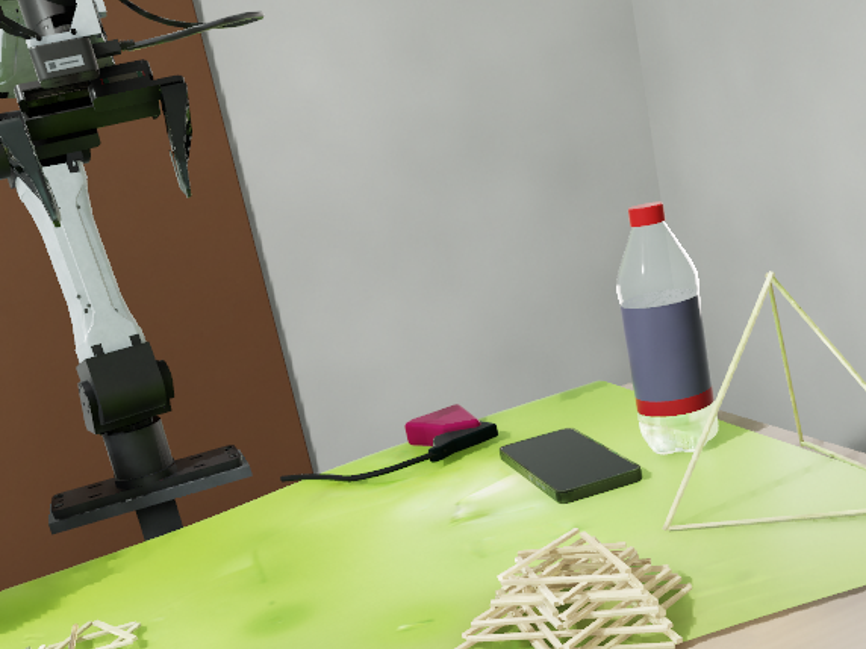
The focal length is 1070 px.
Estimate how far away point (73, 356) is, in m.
2.550
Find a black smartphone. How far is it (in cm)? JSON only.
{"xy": [588, 474], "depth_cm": 90.0}
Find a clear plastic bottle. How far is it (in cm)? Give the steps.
Location: (651, 347)
Edges: (648, 225), (681, 450)
Span in pixels = sqrt((681 - 648)^2 + (450 - 225)^2) = 227 px
Real span ≈ 19.4 cm
Depth = focal length * real span / span in pixels = 1070 * 19.4 / 227 = 91.4 cm
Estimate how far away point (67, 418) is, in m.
2.573
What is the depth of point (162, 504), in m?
1.149
